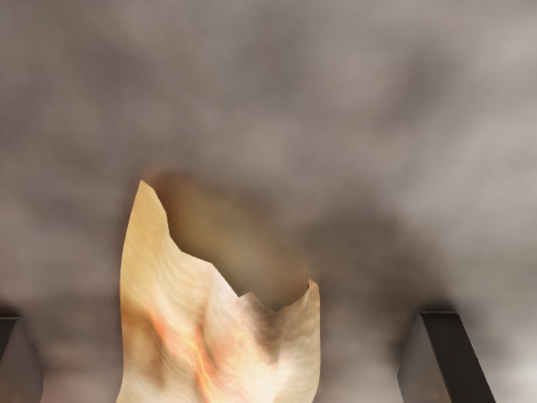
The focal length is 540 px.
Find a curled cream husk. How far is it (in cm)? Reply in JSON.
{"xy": [274, 362], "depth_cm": 8.5}
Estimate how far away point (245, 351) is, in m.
0.083
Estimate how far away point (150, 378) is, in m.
0.100
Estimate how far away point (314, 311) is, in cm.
9.1
